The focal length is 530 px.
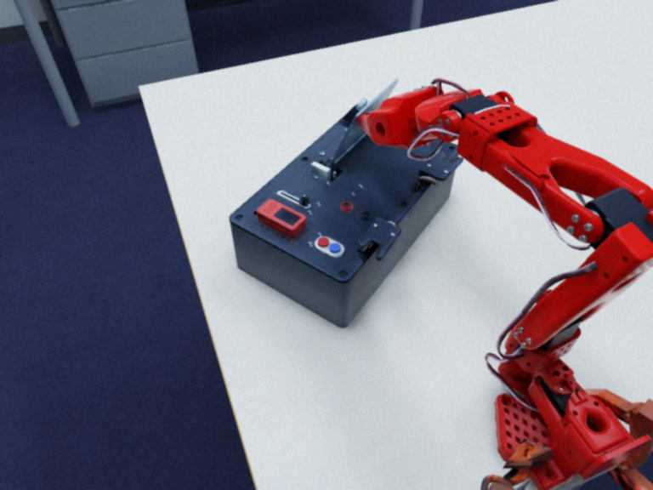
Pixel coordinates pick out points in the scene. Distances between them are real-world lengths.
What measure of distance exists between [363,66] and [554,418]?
2.204 ft

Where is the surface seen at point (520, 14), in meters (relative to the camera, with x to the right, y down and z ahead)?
(0.385, -0.457, 1.052)

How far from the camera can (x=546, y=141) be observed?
0.388 metres

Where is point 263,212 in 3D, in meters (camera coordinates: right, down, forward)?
(-0.066, -0.034, 0.551)

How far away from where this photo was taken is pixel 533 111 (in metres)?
0.832

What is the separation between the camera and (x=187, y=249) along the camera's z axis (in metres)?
0.642

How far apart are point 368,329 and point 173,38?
69.14 inches

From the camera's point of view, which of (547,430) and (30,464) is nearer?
(547,430)

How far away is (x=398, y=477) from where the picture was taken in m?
0.465

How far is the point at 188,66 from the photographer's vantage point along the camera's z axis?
2.070 meters

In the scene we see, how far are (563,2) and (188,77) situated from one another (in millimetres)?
772

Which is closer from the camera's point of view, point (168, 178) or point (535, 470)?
point (535, 470)

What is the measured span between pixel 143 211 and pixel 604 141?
137.6 centimetres

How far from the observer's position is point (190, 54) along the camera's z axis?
6.693ft

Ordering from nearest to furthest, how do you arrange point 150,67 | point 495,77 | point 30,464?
point 495,77, point 30,464, point 150,67

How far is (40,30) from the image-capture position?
5.779 feet

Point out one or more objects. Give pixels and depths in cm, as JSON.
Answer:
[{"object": "black task board box", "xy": [384, 195], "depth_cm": 58.8}]

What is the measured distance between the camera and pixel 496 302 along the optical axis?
58.9cm
